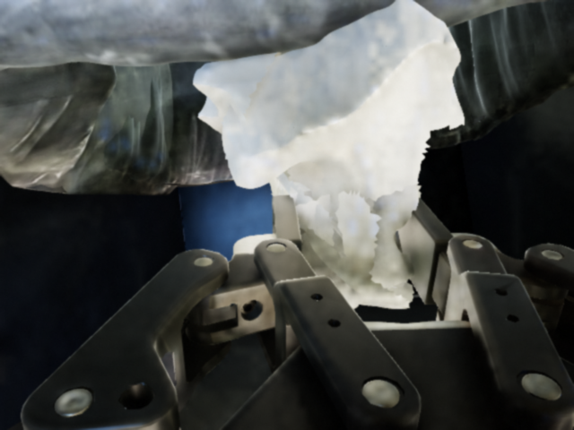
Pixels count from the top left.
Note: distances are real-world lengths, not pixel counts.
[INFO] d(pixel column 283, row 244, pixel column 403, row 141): 5 centimetres.
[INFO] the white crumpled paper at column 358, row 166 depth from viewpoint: 15 centimetres.
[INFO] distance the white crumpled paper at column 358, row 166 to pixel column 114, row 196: 42 centimetres.
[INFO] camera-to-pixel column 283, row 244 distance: 13 centimetres.
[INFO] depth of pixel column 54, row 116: 24 centimetres.
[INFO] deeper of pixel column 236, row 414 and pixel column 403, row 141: Pixel column 403, row 141.
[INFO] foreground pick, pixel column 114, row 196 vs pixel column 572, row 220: Pixel column 572, row 220.
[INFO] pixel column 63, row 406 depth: 8 centimetres.
